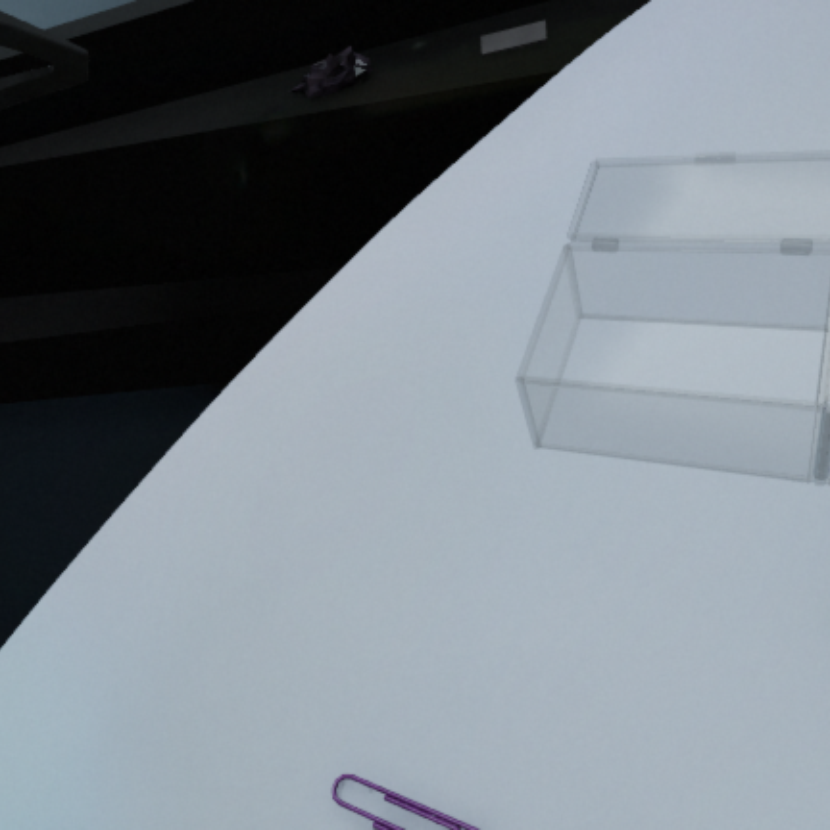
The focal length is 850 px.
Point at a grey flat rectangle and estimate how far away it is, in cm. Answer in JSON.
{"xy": [504, 45], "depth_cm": 107.5}
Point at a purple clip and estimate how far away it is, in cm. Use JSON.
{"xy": [410, 805], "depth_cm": 21.5}
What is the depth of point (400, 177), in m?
1.184
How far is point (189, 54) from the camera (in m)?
1.235
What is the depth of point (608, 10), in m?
1.055
